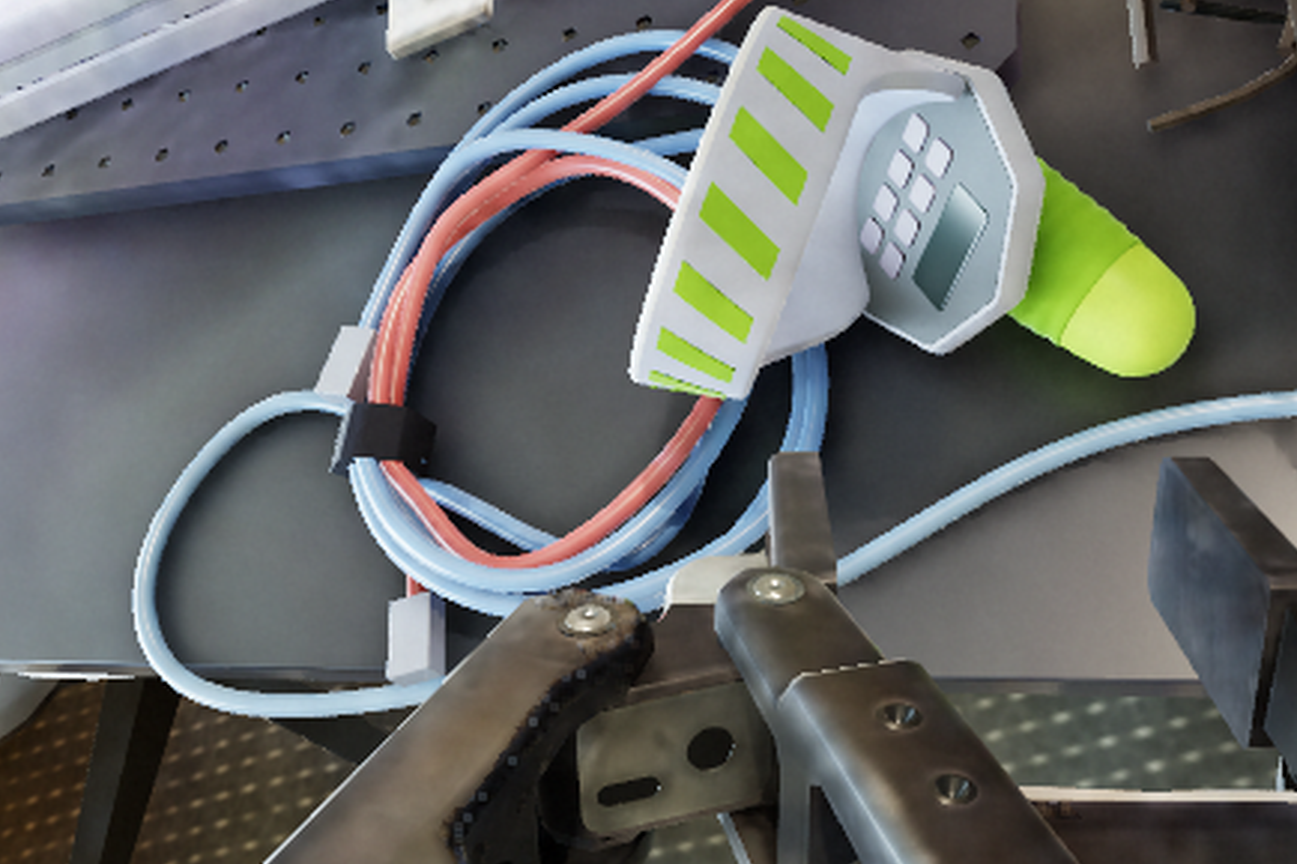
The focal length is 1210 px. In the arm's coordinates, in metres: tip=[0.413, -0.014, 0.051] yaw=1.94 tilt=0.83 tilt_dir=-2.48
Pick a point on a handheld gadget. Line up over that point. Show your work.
Handheld gadget: at (844, 216)
Spot straight below the gripper: (1054, 678)
Offset right in the picture ≈ -0.039 m
Offset up in the picture ≈ 0.114 m
Picture right, in the arm's axes = (cos(yaw), sin(yaw)) = (cos(1.94), sin(1.94)) = (-0.361, 0.933)
Picture up, in the arm's axes = (-sin(yaw), cos(yaw)) = (-0.933, -0.361)
Move = offset right × picture right + offset up × picture up = -0.039 × (-0.361, 0.933) + 0.114 × (-0.933, -0.361) = (-0.092, -0.078) m
New position = tip + move = (0.413, -0.014) + (-0.092, -0.078) = (0.321, -0.092) m
Length of the move = √((-0.092)² + (-0.078)²) = 0.121 m
Already lined up (within 0.02 m)? 0.121 ≥ 0.02, so no
